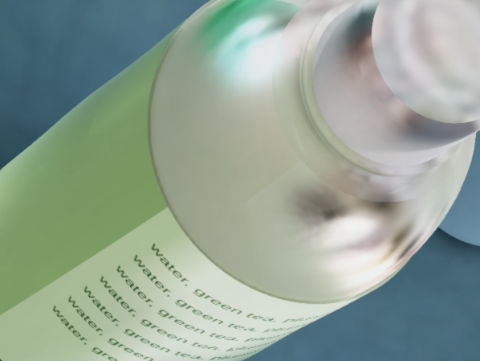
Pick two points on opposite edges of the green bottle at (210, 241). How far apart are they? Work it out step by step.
Physical size ≈ 6.0 cm
Edges: (108, 81), (274, 342)
Apparent size = sqrt((274 - 108)^2 + (342 - 81)^2) = 309 px
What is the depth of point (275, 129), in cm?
53.7
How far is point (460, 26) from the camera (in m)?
0.522
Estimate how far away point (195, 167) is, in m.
0.553
